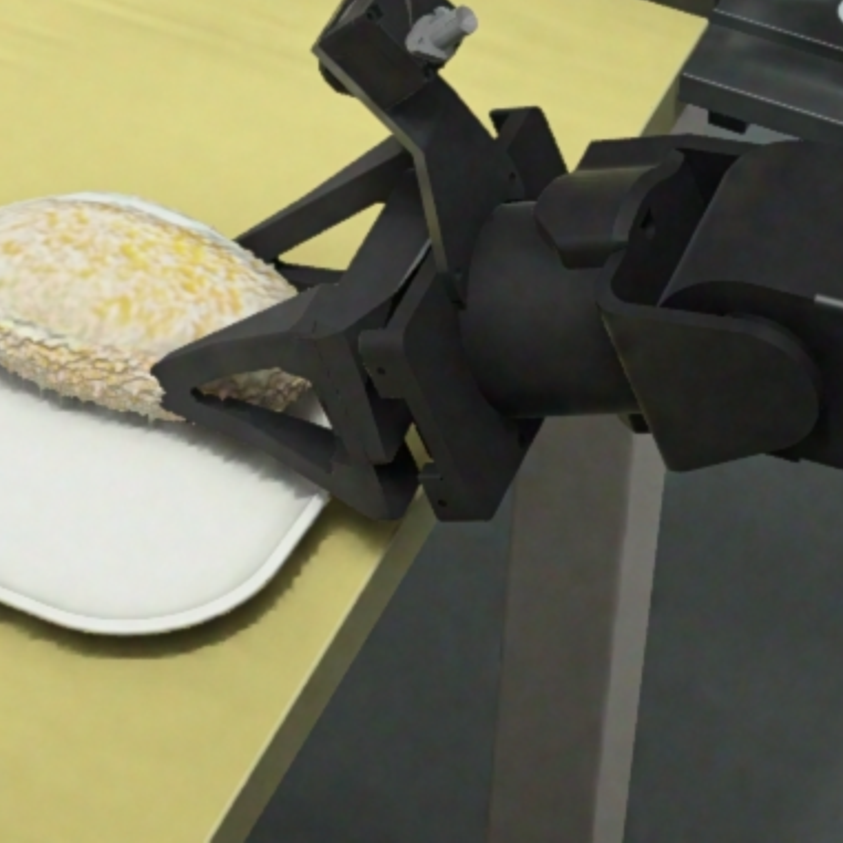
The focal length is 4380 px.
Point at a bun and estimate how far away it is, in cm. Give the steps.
Position in the image: (56, 259)
Endpoints: (48, 389), (156, 201)
Span in pixels = √((156 − 48)² + (389 − 201)²) = 217 px
Physical span ≈ 6.0 cm
Depth = focal length × physical span ÷ span in pixels = 4380 × 6.0 ÷ 217 = 121.1 cm
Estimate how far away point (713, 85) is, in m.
1.327
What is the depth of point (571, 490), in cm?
175.3
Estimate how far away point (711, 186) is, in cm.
114.1
